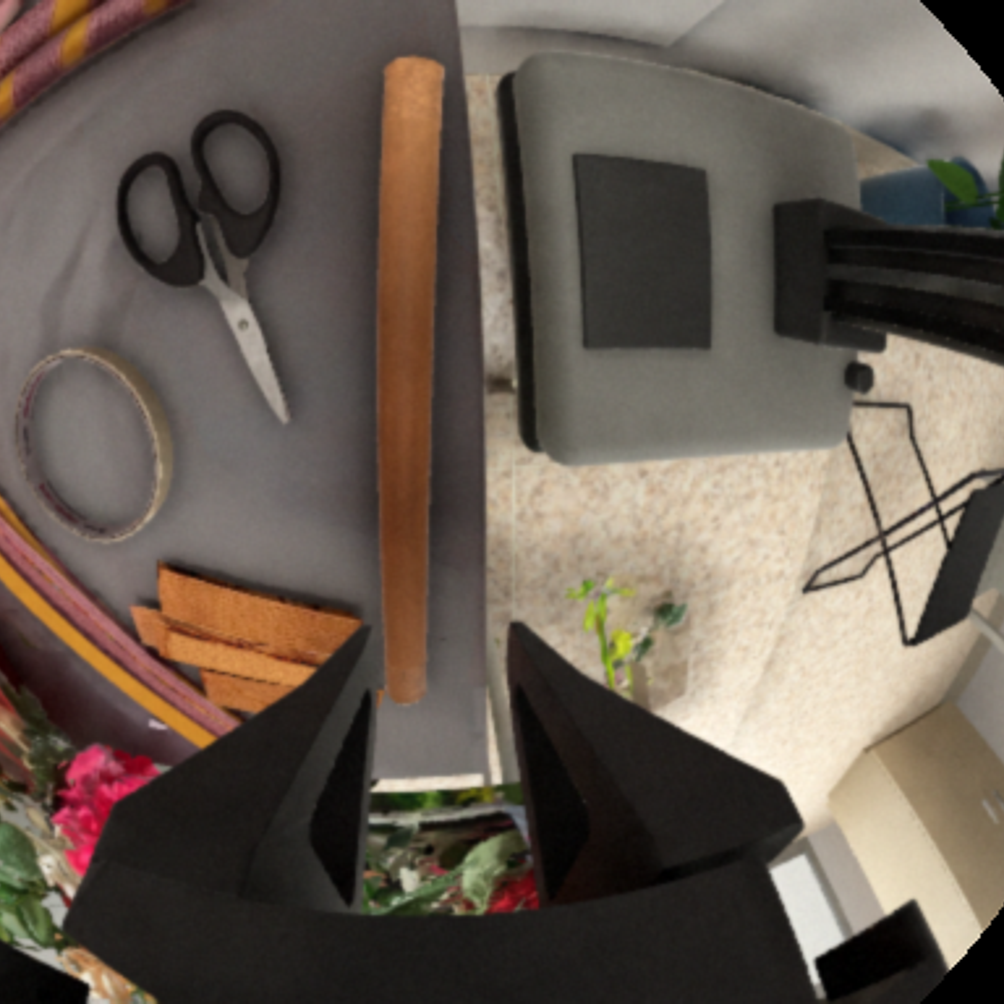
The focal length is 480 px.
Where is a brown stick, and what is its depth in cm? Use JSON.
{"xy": [406, 586], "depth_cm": 17.2}
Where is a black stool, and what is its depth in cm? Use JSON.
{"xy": [973, 534], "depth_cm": 43.5}
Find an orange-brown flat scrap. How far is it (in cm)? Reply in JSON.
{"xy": [299, 628], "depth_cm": 18.9}
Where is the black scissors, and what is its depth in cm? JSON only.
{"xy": [249, 231], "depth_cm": 12.7}
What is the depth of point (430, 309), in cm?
13.6
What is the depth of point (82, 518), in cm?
17.1
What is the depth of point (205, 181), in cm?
11.8
